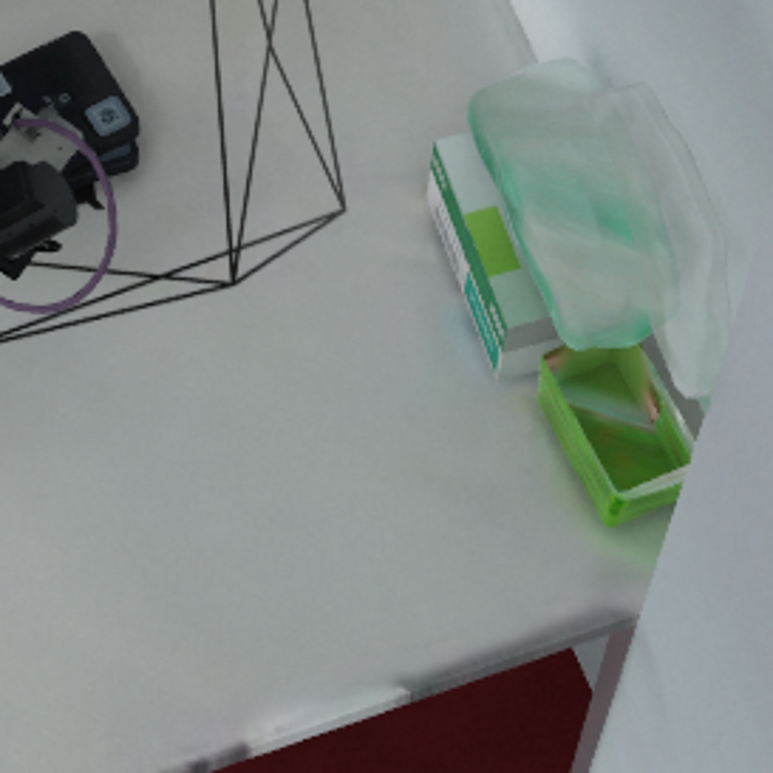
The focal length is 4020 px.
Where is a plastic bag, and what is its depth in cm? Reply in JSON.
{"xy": [624, 222], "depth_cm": 321.3}
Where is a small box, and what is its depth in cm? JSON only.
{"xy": [502, 369], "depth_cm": 332.0}
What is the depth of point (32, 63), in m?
3.43
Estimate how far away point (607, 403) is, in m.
3.33
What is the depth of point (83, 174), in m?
3.40
